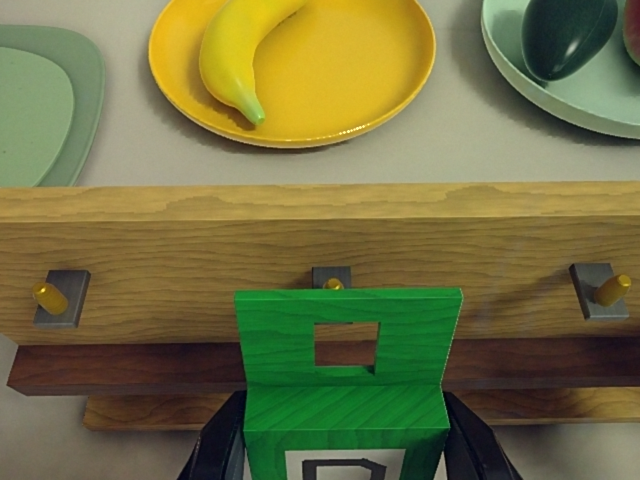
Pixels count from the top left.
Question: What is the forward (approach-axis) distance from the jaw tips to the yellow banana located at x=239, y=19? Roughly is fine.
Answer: 27 centimeters

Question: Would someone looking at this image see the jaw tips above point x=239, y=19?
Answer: no

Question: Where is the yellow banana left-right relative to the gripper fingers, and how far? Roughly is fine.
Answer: left 6 centimeters

